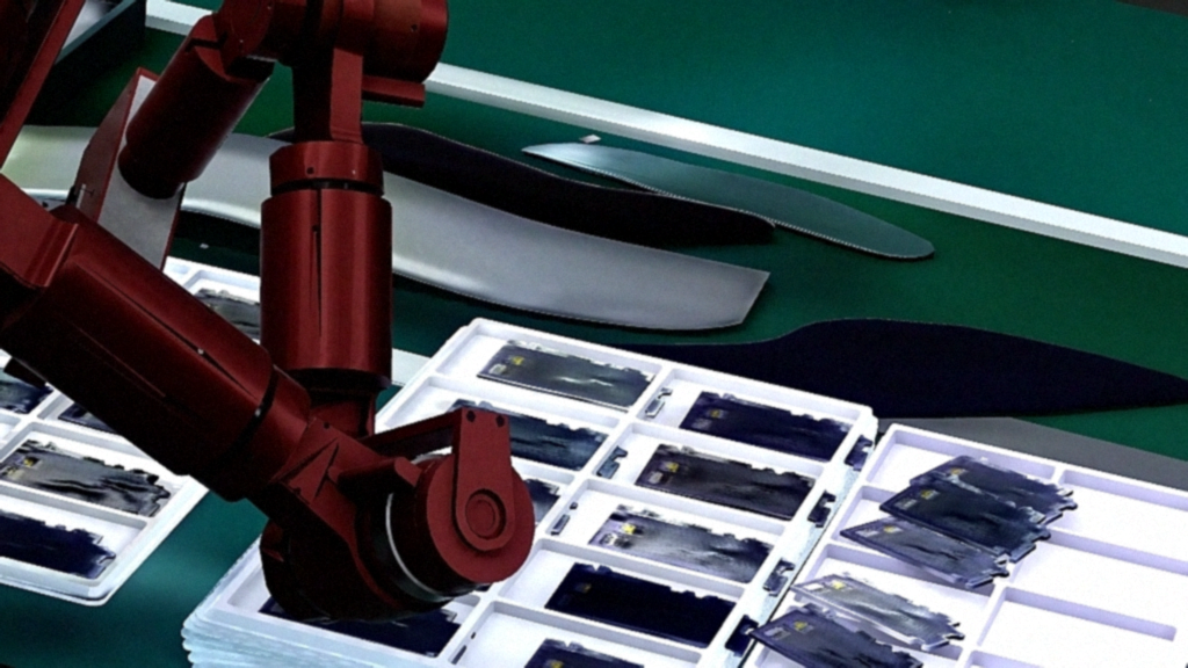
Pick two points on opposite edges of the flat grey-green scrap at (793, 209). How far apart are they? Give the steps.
True size ≈ 27.9 cm
Edges: (558, 143), (935, 249)
Size in the image = √((935 − 558)² + (249 − 143)²) = 392 px
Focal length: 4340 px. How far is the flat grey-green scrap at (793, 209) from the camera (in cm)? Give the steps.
Distance from the camera = focal length × true size ÷ size in the image = 4340 × 27.9 ÷ 392 = 308.9 cm
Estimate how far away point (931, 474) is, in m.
2.53
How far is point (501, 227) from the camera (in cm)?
283.1
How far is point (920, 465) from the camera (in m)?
2.57
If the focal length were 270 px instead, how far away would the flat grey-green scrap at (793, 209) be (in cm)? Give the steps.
Distance from the camera = focal length × true size ÷ size in the image = 270 × 27.9 ÷ 392 = 19.2 cm
